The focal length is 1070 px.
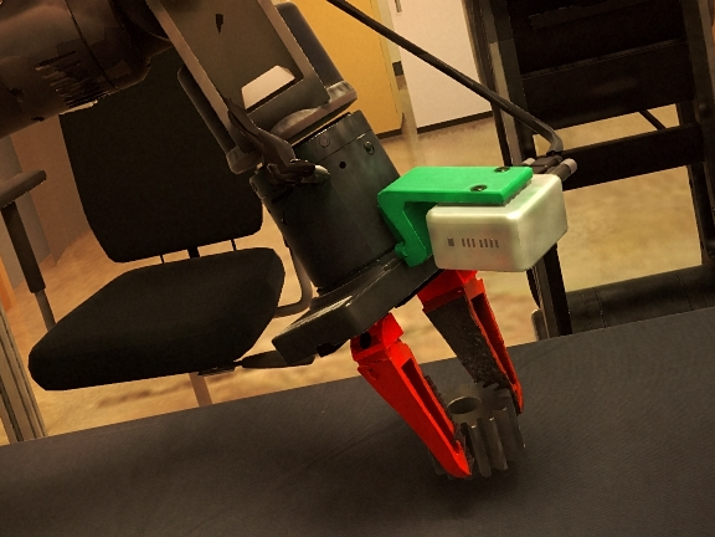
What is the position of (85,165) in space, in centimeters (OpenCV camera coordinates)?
(-55.8, -21.0, 216.0)

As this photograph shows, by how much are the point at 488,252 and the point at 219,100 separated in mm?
121

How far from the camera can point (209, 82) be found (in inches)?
16.46

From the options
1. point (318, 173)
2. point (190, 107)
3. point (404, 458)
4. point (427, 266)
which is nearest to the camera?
point (318, 173)

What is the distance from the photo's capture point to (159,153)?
2.134 metres

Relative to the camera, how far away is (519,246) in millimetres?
393

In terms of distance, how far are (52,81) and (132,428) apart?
10.45 inches

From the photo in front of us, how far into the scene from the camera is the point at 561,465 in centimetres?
48.3

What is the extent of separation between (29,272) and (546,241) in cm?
181.3

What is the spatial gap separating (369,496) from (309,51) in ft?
0.675

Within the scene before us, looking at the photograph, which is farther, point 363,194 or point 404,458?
point 404,458

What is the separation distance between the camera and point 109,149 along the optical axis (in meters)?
2.145

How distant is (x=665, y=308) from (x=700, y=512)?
19.09 inches

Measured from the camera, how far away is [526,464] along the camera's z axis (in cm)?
49.0

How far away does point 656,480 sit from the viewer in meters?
0.454

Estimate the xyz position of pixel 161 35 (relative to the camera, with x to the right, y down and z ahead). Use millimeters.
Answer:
(-78, -93, 423)

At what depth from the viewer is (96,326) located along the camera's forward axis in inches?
76.14

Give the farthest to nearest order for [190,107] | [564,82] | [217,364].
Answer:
[190,107] → [217,364] → [564,82]

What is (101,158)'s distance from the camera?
2151 mm

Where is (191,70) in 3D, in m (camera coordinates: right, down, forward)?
(-0.065, -0.078, 0.417)

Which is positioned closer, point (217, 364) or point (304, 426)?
point (304, 426)

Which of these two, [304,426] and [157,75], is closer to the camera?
[304,426]

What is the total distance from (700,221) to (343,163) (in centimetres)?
57.2
